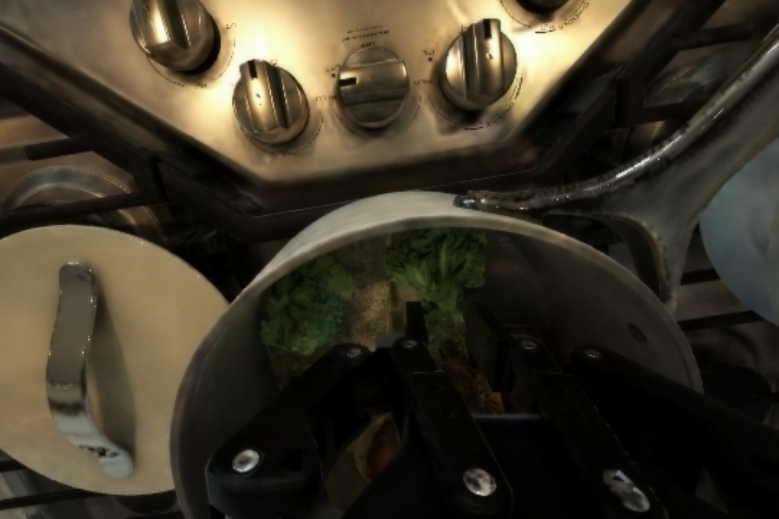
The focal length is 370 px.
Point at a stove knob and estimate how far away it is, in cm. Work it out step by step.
Location: (486, 51)
Edge pixels: (460, 34), (496, 101)
Span in the image = sqrt((496 - 460)**2 + (101 - 34)**2) = 76 px
Real span ~ 4.1 cm
Depth = focal length * real span / span in the image = 370 * 4.1 / 76 = 20.0 cm
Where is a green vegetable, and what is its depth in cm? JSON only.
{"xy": [313, 287], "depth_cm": 18.6}
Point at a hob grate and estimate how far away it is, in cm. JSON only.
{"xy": [81, 130], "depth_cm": 20.5}
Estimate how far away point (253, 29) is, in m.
0.22
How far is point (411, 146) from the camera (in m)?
0.24
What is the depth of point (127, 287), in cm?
22.0
